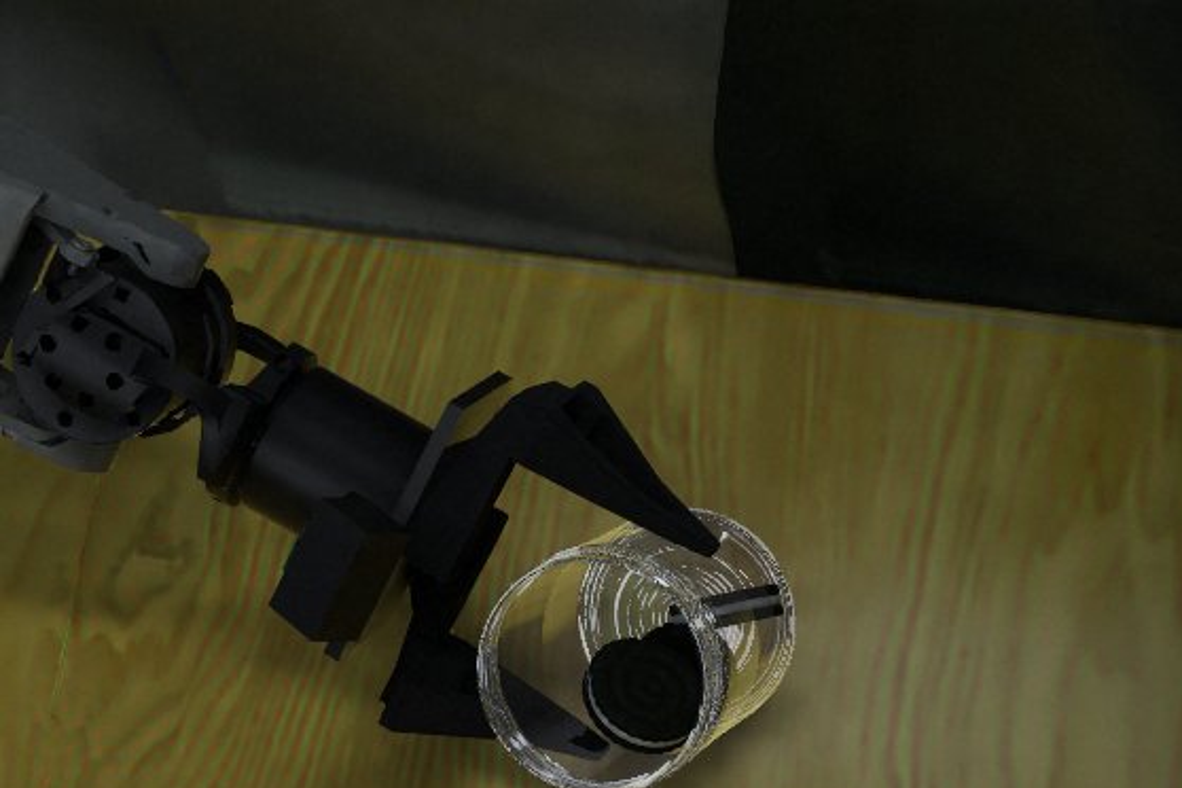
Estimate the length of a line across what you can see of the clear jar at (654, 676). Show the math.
Real size: about 8.0 cm
Edge pixels: (569, 549), (703, 749)
Size in pixels = sqrt((703 - 569)^2 + (749 - 549)^2) = 241 px
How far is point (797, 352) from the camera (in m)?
1.38
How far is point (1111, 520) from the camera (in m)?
1.34
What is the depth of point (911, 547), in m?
1.33
